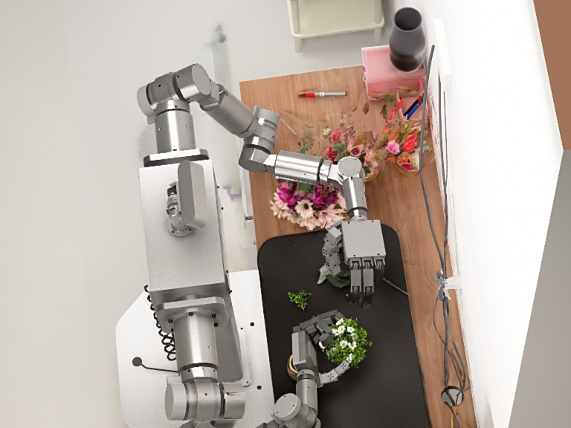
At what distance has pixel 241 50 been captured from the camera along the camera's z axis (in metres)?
5.79

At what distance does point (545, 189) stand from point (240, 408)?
1362 millimetres

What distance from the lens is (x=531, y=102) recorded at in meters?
2.85

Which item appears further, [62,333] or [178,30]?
[178,30]

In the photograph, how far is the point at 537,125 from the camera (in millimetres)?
2813

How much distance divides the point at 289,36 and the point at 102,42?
2.010 feet

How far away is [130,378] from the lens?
4.91 meters

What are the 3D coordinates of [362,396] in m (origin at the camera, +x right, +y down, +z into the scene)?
(0.195, 0.461, 4.494)

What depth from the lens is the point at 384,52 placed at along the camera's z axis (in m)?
4.79

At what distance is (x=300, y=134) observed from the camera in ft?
15.81

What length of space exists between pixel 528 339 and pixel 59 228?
2.54m

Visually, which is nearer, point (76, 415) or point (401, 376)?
point (401, 376)

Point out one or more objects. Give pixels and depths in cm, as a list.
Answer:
- green foliage ball (334,350): 438.8 cm
- dark vase (402,53): 464.5 cm
- flower bouquet (369,161): 458.9 cm

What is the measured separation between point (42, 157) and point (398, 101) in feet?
4.55

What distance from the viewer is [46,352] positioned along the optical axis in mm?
5387

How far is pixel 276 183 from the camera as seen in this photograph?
4762 mm

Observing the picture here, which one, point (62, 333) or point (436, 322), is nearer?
point (436, 322)

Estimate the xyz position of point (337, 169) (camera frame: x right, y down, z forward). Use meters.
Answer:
(0.128, -0.109, 4.397)
